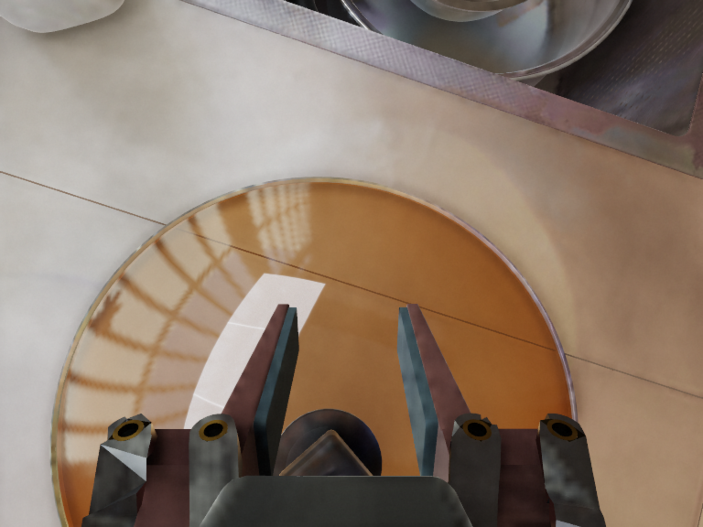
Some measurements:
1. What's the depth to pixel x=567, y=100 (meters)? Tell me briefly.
About 0.272 meters from the camera.
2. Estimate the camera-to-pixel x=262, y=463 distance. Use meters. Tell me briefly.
0.101 meters, roughly.
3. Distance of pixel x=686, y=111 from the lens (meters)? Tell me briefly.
It's about 0.285 meters away.
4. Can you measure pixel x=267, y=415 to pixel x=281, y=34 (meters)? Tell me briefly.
Best guess: 0.251 meters.
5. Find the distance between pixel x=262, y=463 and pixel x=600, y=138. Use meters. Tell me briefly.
Approximately 0.291 meters.
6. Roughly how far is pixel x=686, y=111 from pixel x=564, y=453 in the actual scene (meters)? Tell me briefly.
Looks like 0.319 meters.
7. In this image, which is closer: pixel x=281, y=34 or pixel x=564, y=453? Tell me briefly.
pixel x=564, y=453
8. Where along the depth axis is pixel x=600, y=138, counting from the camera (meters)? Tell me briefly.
Roughly 0.272 meters from the viewpoint.
